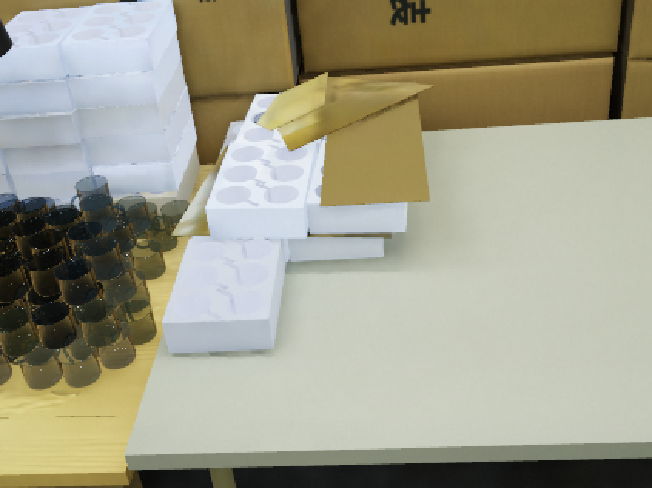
* **depth to the brown cardboard sheet at [352, 99] (m):** 1.56
* **depth to the white foam block at [205, 297] (m):** 1.20
* **depth to pixel [208, 391] (m):** 1.11
* **depth to pixel [483, 193] (m):** 1.47
* **depth to pixel [651, 77] (m):** 1.65
* **depth to pixel [614, 217] (m):** 1.37
* **3D dist the brown cardboard sheet at [352, 99] to the white foam block at [205, 297] (m):** 0.55
* **pixel [181, 422] distance to camera (m):** 1.07
